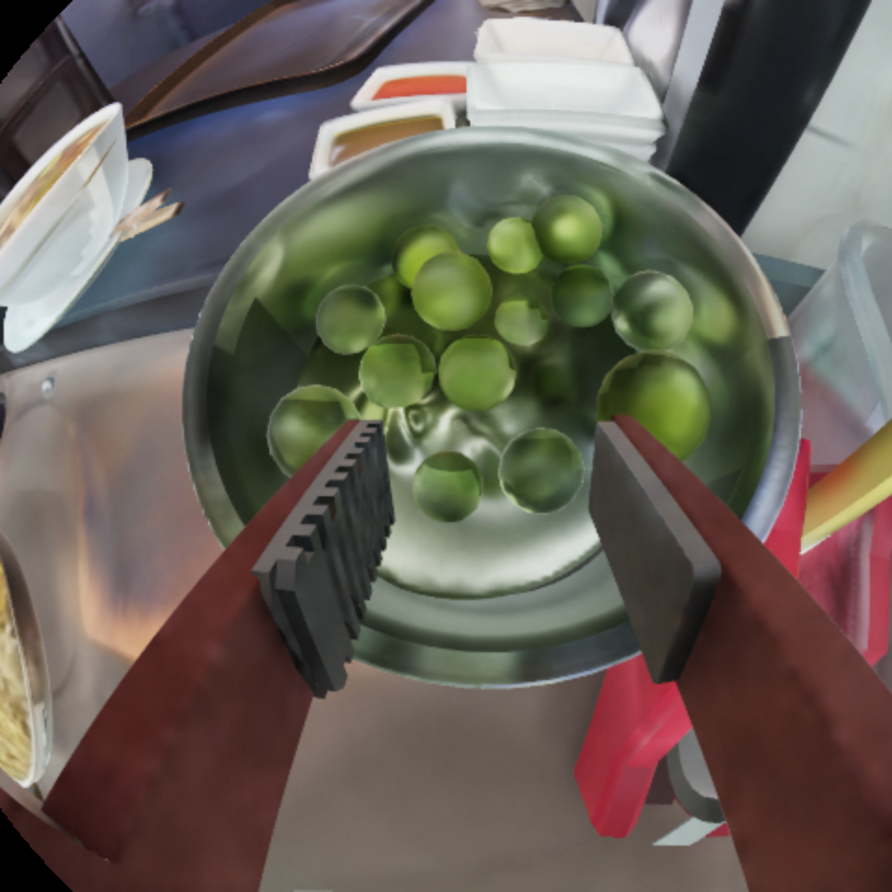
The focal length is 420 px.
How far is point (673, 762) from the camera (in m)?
0.107
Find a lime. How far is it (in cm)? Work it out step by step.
Pixel: (467, 367)
Endpoints: (438, 372), (516, 372)
Span in pixels = 516 − 438 = 78 px
Physical span ≈ 2.3 cm
Distance from the camera = focal length × physical span ÷ span in pixels = 420 × 2.3 ÷ 78 = 12.4 cm
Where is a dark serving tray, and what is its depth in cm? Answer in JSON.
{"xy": [274, 54], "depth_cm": 28.1}
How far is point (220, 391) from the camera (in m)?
0.094
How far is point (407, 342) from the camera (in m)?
0.124
